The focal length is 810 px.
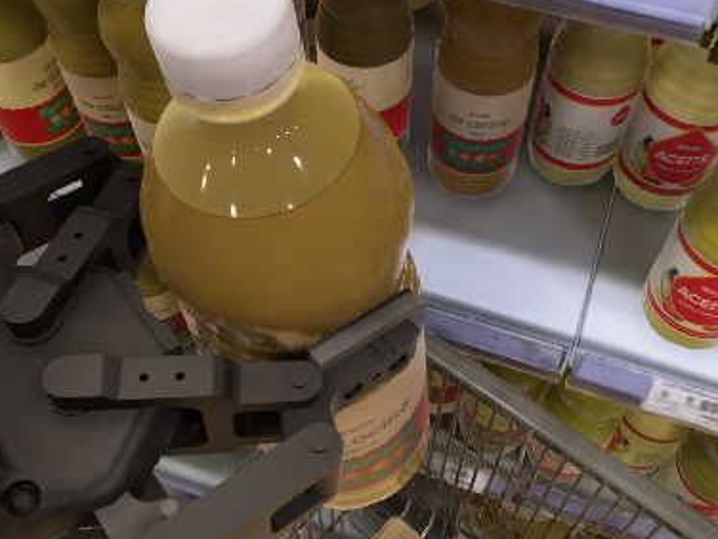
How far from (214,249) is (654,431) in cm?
69.4

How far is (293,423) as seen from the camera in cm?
21.0

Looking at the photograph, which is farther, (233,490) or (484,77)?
(484,77)

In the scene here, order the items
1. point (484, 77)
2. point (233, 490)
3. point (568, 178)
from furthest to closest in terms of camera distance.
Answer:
point (568, 178) → point (484, 77) → point (233, 490)

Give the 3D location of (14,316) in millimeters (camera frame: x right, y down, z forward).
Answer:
(-89, 12, 211)

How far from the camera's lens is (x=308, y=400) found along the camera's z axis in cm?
20.9

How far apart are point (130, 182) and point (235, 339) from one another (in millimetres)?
62

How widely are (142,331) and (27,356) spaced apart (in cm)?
3.0

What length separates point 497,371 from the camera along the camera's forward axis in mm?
744

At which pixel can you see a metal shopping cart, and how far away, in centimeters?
(476, 379), 55.9 centimeters

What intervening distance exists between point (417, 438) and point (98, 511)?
0.171m

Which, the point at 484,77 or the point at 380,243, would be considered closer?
the point at 380,243

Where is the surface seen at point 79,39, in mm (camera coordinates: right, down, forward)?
(-205, -169, 600)

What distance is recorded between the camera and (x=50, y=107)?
27.09 inches

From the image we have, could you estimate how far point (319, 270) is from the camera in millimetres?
201

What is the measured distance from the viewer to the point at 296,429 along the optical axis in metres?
0.209

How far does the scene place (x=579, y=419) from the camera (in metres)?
0.762

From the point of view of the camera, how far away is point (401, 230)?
21.7 centimetres
